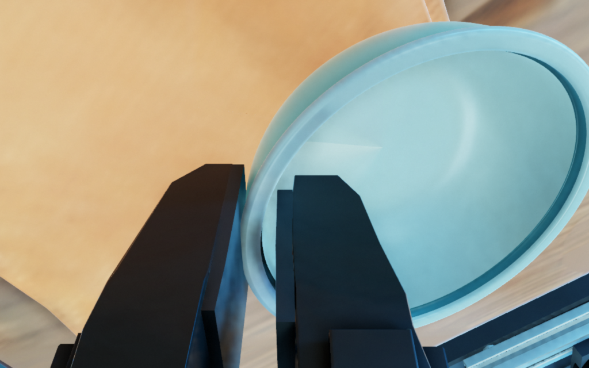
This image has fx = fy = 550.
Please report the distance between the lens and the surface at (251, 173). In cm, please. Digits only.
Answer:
9.4
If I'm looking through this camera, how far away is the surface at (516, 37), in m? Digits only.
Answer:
0.082
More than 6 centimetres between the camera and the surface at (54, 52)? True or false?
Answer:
true
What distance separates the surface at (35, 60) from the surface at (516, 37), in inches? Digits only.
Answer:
3.9
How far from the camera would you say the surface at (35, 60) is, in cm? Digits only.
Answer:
12.2
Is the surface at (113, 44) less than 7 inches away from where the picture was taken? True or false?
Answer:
true
